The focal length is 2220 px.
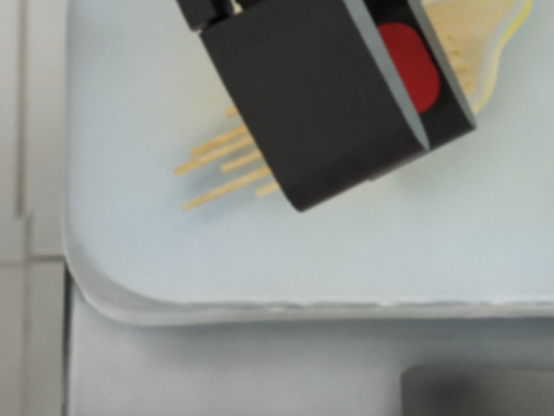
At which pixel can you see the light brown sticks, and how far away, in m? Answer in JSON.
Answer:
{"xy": [216, 154], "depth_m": 0.728}

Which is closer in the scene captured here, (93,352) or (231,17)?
(231,17)

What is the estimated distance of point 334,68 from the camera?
1.871 feet

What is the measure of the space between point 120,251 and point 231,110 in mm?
59

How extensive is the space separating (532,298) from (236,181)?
0.341ft

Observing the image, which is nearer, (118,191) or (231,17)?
(231,17)

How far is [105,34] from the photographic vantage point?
750 millimetres

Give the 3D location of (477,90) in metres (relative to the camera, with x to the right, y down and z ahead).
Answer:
(0.066, -0.039, 0.735)

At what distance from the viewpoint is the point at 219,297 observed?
728 millimetres

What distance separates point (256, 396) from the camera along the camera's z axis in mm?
754

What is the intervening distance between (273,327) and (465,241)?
0.076 meters

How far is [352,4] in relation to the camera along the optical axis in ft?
1.897

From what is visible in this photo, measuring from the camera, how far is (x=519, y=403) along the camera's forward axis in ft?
2.445

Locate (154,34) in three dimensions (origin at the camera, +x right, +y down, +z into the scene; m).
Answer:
(-0.041, -0.059, 0.749)

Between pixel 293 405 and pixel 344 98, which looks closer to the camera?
pixel 344 98

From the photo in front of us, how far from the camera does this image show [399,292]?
72.6 cm

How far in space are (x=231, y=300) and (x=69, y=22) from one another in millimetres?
111

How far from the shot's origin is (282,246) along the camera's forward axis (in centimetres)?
73.1
